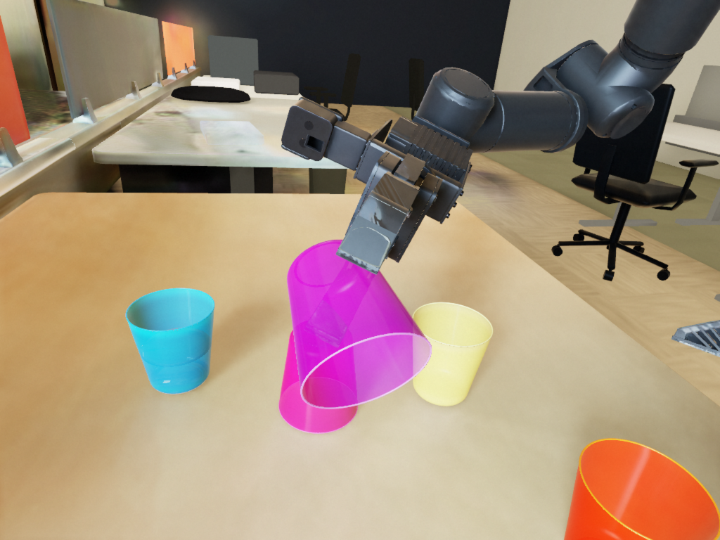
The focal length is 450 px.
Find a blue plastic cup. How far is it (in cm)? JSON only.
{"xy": [186, 339], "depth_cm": 40.3}
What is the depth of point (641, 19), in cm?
51.8
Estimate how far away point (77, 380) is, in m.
0.447
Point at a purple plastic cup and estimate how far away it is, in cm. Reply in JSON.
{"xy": [381, 342], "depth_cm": 29.6}
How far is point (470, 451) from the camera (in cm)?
40.2
